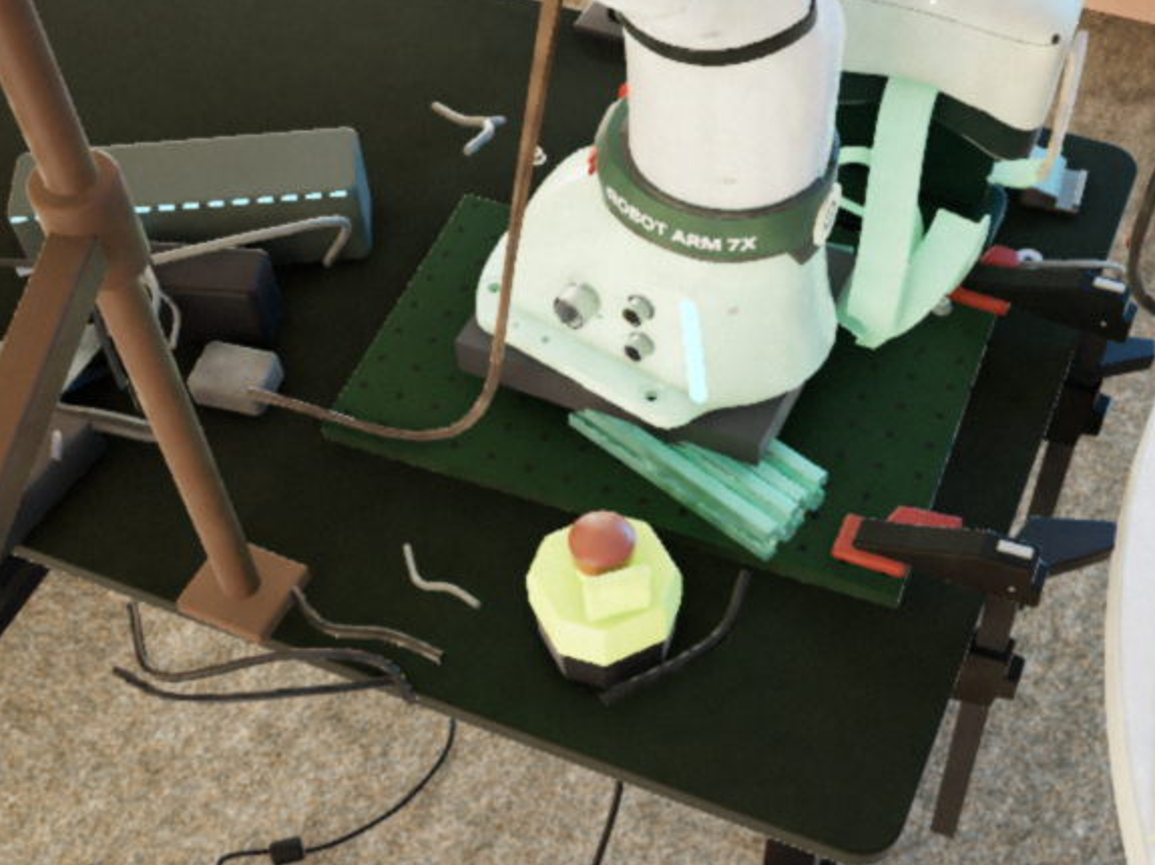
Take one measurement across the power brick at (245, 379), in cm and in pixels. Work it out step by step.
Actual span ≈ 5.4 cm
Edge pixels: (193, 369), (277, 386)
Span in pixels = √((277 - 193)² + (386 - 369)²) = 86 px
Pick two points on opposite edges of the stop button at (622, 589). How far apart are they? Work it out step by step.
Actual span ≈ 8.6 cm
Edge pixels: (540, 631), (674, 564)
Span in pixels = √((674 - 540)² + (631 - 564)²) = 150 px
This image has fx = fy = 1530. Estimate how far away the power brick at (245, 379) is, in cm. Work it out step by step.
Distance = focal length · actual span / span in pixels = 1530 · 5.4 / 86 = 96.1 cm
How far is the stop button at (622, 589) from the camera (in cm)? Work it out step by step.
Distance = focal length · actual span / span in pixels = 1530 · 8.6 / 150 = 87.7 cm
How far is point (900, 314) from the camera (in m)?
0.95
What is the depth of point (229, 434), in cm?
98.8
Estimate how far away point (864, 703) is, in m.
0.87
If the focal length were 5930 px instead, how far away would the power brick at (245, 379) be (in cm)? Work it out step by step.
Distance = focal length · actual span / span in pixels = 5930 · 5.4 / 86 = 372.3 cm
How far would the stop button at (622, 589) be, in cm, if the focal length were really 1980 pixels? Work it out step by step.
Distance = focal length · actual span / span in pixels = 1980 · 8.6 / 150 = 113.5 cm
